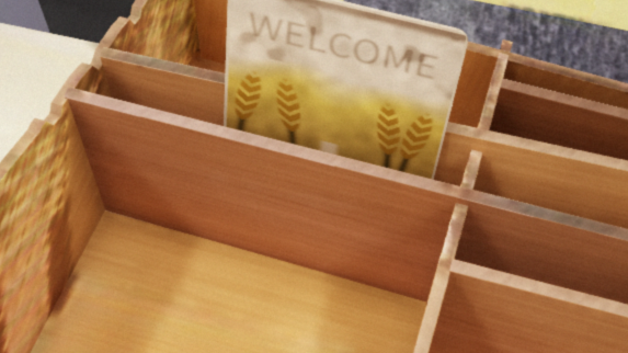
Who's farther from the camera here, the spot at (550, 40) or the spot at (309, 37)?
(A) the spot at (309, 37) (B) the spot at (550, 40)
B
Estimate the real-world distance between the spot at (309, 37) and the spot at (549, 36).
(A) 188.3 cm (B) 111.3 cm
B
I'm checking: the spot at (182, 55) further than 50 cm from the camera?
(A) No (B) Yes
A
